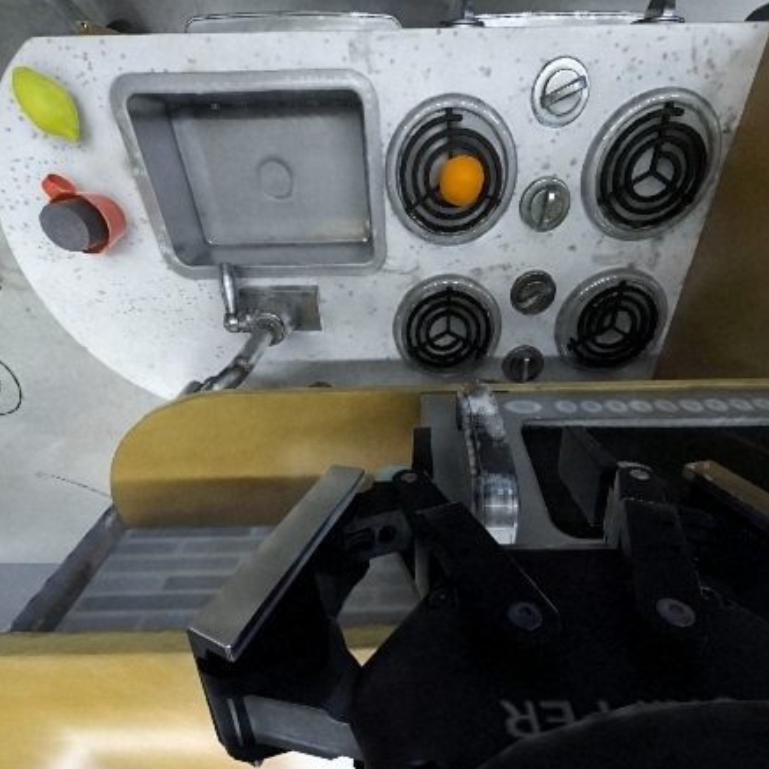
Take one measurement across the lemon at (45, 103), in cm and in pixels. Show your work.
Actual span: about 4.0 cm
Endpoints: (30, 119), (62, 88)
Apparent span = sqrt((62 - 30)^2 + (119 - 88)^2) = 45 px
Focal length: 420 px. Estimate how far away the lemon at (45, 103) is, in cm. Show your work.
Depth = focal length * actual span / apparent span = 420 * 4.0 / 45 = 37.3 cm
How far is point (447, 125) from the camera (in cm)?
39.9
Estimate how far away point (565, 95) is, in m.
0.382
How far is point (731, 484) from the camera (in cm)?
10.9
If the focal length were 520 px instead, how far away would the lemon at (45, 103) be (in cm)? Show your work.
Depth = focal length * actual span / apparent span = 520 * 4.0 / 45 = 46.2 cm
